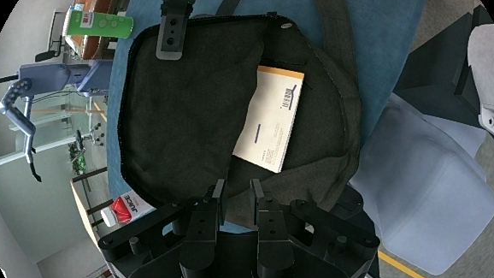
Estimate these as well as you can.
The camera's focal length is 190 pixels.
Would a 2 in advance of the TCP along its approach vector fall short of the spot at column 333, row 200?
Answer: Yes
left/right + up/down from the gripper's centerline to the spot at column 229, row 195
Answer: Jog 0.8 in left and 3.7 in down.
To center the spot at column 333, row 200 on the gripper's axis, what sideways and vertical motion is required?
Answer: Slide 5.3 in right and 2.2 in down.
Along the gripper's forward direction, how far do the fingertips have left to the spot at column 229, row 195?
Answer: Around 7.5 in forward.
